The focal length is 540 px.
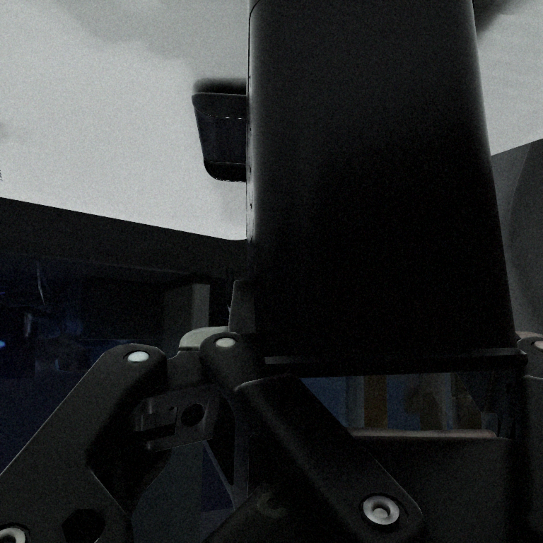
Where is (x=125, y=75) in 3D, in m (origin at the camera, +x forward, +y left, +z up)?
(0.213, 0.058, 0.078)

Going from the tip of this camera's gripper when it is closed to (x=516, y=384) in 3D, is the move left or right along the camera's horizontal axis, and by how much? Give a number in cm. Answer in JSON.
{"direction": "right", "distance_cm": 2.6}

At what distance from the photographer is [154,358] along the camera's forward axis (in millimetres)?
112

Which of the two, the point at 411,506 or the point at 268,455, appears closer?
the point at 411,506

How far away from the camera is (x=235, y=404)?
10.2 cm

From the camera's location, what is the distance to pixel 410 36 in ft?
0.403

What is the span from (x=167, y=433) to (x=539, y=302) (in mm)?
835

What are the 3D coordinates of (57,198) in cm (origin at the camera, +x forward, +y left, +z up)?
(36.9, 14.7, 5.0)

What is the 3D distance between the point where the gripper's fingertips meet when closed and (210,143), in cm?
13.0

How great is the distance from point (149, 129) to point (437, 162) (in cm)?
17.8

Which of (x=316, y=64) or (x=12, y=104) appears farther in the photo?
(x=12, y=104)

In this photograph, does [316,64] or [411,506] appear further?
[316,64]

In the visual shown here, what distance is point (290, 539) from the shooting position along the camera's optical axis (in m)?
0.076

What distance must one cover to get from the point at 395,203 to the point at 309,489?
63mm

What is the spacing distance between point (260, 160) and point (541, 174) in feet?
2.618

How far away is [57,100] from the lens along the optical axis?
0.766ft

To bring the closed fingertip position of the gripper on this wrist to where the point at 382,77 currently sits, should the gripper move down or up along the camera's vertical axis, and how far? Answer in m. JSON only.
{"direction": "up", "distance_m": 0.054}

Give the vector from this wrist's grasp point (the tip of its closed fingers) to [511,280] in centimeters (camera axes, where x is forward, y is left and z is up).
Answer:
(63.1, -33.5, -0.3)

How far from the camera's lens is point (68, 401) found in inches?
3.87

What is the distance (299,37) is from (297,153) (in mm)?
28

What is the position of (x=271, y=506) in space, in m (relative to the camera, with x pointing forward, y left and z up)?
(0.081, 0.000, -0.036)

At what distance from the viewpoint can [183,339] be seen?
0.132 meters

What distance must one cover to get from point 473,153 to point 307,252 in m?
0.044

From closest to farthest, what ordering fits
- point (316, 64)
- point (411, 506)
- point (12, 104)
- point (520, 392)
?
point (411, 506), point (520, 392), point (316, 64), point (12, 104)

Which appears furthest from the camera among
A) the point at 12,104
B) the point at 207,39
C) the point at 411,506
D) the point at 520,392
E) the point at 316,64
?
the point at 12,104

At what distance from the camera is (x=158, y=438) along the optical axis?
0.116 m

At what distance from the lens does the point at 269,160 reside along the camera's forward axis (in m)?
0.120
